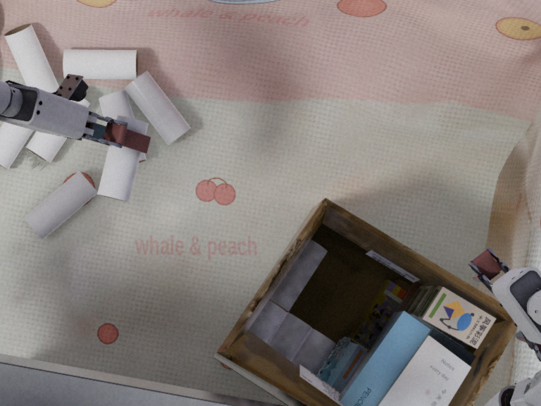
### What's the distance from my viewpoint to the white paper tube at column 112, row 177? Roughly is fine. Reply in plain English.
Roughly 1.9 m from the viewpoint.

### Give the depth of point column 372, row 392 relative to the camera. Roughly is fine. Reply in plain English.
Its depth is about 2.0 m.

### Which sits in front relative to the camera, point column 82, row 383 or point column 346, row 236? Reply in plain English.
point column 82, row 383

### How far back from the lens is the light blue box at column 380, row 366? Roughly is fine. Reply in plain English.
Looks like 2.0 m.

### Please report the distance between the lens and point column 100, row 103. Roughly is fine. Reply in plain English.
2.1 m.

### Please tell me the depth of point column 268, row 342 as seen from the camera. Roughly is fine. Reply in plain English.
The camera is 2.1 m from point column 268, row 342.

